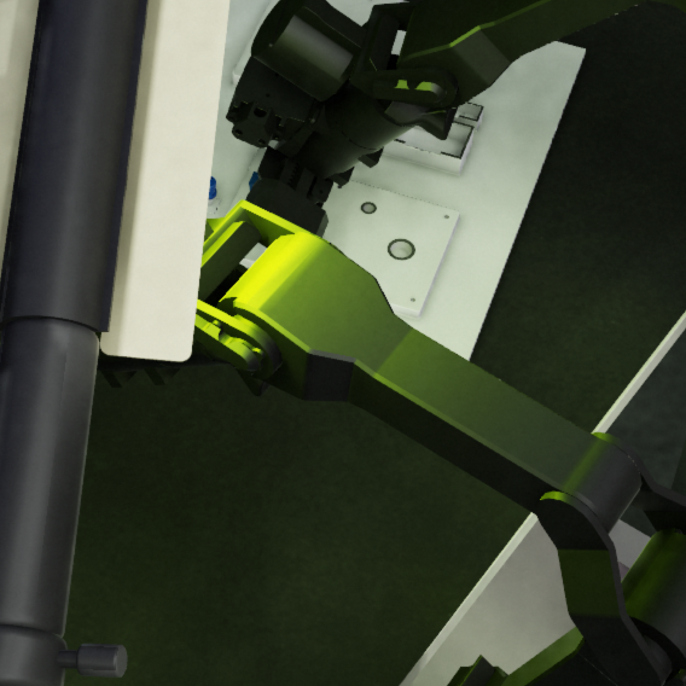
What distance separates the light stand seen at [106, 6] from the camera? A rough figure will do. Reply in plain English.
Answer:
About 1.0 m from the camera.
Range to point [576, 315]? A rough figure will do. Reply in plain English.
Answer:
Maybe 1.7 m.
What's the range from the camera to point [204, 588]? A rough figure will do. Reply in plain English.
Answer:
Point [204, 588] sits about 1.6 m away.
Please determine how far apart the light stand seen at [106, 6] and point [324, 522] are. A rough figure will do. Reply in plain English.
Answer:
That's roughly 0.7 m.
How far from the camera would you say point [460, 505] is? A rough figure will do. Reply in plain English.
Answer:
It's about 1.6 m away.
Point [324, 522] closer than point [174, 117]? Return a boolean.
Answer:
false
Give me the range from the camera to point [230, 315]. A rough figure will do. Reply in plain English.
Answer:
Point [230, 315] sits about 1.1 m away.
